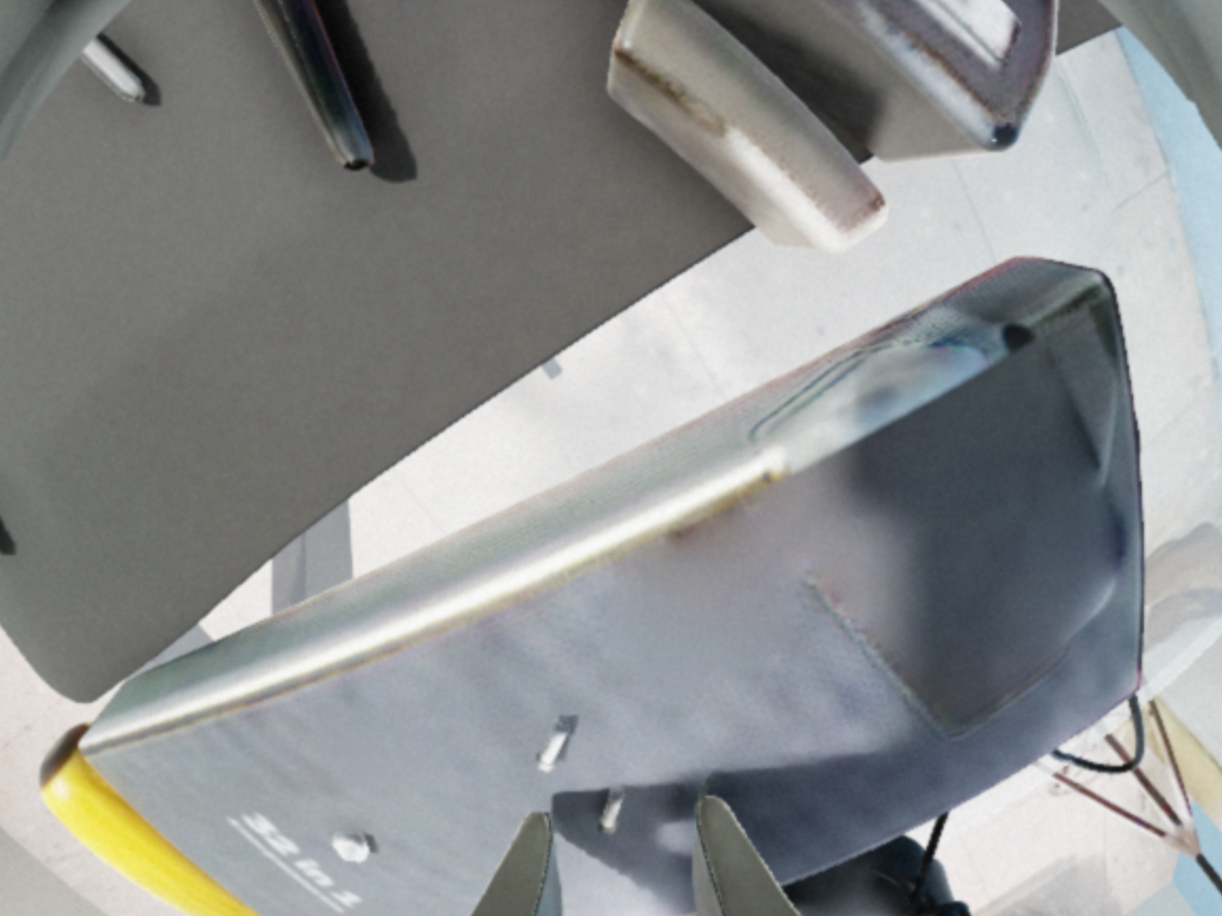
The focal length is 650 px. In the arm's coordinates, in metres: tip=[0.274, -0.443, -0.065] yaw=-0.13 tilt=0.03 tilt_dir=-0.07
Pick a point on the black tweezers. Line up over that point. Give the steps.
Black tweezers: at (330, 106)
Spot straight below the gripper: (622, 802)
Gap right in the picture ~ -0.034 m
Gap up in the picture ~ 0.107 m
Picture right, in the arm's axes = (cos(yaw), sin(yaw)) = (cos(-0.13), sin(-0.13)) = (0.992, -0.130)
Picture up, in the arm's axes = (-sin(yaw), cos(yaw)) = (0.130, 0.992)
Move = gap right * picture right + gap up * picture up = -0.034 * (0.992, -0.130) + 0.107 * (0.130, 0.992) = (-0.020, 0.111) m
New position = tip + move = (0.274, -0.443) + (-0.020, 0.111) = (0.254, -0.332) m
Distance to move = sqrt((-0.020)**2 + 0.111**2) = 0.113 m
Lined up to begin with (within 0.02 m)? 0.113 >= 0.02, so no
